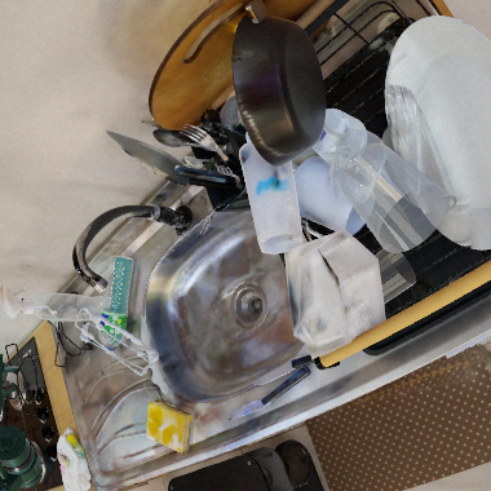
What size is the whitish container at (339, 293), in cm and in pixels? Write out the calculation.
Physical span: about 12.8 cm
Edge pixels: (327, 235), (342, 346)
Span in pixels = sqrt((342 - 327)^2 + (346 - 235)^2) = 112 px
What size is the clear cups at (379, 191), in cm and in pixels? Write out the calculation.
Physical span: about 14.5 cm
Edge pixels: (333, 154), (431, 233)
Span in pixels = sqrt((431 - 333)^2 + (233 - 154)^2) = 126 px
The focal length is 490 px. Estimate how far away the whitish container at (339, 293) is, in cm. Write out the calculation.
Depth = focal length * physical span / span in pixels = 490 * 12.8 / 112 = 56.0 cm
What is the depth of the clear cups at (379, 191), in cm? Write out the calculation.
Depth = focal length * physical span / span in pixels = 490 * 14.5 / 126 = 56.4 cm
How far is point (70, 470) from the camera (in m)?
1.102
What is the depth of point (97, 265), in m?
1.119
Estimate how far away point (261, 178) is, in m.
0.579
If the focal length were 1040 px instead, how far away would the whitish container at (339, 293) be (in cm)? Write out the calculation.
Depth = focal length * physical span / span in pixels = 1040 * 12.8 / 112 = 118.9 cm
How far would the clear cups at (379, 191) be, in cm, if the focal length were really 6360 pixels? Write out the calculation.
Depth = focal length * physical span / span in pixels = 6360 * 14.5 / 126 = 731.9 cm
